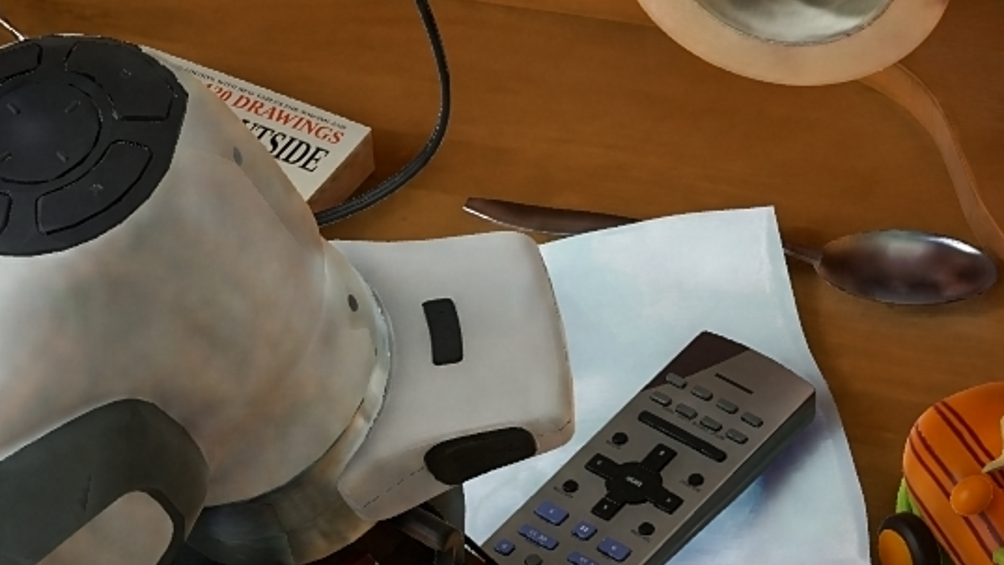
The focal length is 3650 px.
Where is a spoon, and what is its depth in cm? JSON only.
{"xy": [962, 265], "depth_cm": 136.4}
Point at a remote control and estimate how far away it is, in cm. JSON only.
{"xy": [631, 500], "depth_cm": 124.9}
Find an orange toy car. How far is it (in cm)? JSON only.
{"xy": [990, 502], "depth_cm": 120.7}
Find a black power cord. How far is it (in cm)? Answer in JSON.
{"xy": [364, 200], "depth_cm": 134.3}
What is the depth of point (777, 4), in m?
1.279
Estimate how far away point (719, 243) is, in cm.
136.1
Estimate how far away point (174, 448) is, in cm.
94.4
